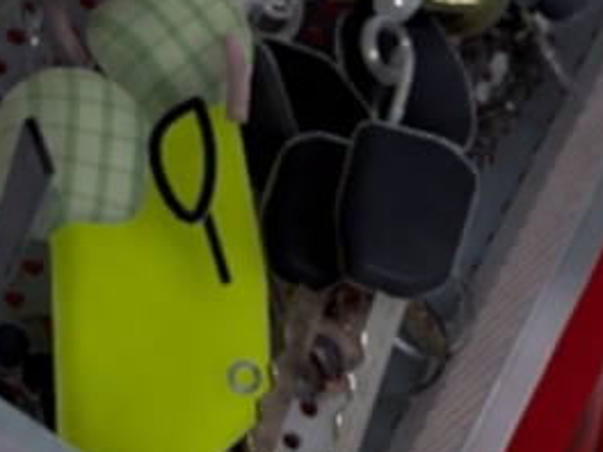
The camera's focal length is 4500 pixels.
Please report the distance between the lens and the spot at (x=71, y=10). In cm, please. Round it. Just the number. 95
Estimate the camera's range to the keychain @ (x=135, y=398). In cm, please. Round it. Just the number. 87
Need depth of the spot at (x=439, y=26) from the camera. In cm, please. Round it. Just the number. 97
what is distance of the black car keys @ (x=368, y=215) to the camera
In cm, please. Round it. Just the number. 90
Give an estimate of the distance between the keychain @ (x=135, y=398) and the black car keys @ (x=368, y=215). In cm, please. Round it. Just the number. 6
